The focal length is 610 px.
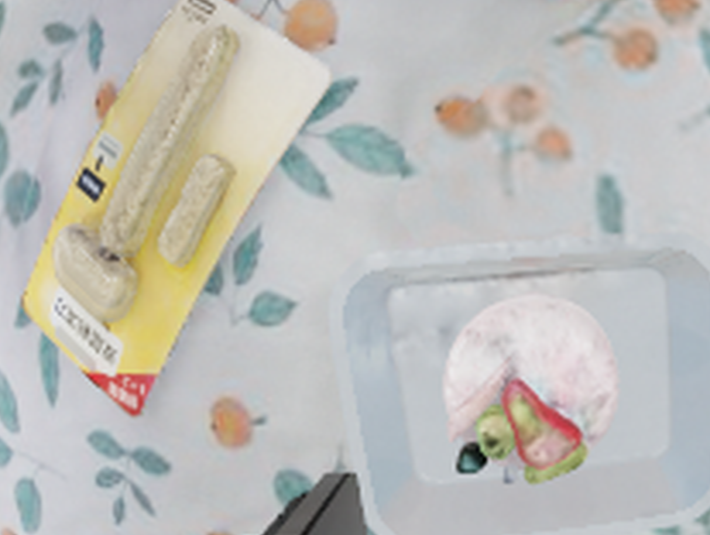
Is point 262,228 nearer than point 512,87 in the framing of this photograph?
No

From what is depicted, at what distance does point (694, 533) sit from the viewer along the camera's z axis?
0.742 feet

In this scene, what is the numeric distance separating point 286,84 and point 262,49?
0.022 meters

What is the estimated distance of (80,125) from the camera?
11.74 inches

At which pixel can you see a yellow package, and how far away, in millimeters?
(128, 286), 283 millimeters

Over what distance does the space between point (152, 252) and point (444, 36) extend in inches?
6.53

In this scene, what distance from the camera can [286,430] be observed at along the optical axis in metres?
0.275

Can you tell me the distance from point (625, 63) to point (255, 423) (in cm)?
23.0

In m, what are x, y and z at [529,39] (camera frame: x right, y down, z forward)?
(0.069, -0.097, 0.234)

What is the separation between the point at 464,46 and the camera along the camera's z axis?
24.2 centimetres

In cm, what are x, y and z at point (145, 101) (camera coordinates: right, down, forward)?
(-10.6, -8.0, 28.3)

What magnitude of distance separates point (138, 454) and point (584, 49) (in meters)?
0.290

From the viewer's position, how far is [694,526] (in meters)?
0.226

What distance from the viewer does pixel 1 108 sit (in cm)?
31.6

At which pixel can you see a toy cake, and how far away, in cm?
(505,399), 20.5 cm

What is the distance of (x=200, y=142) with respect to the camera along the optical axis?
275 mm

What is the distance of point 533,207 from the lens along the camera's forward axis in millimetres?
238
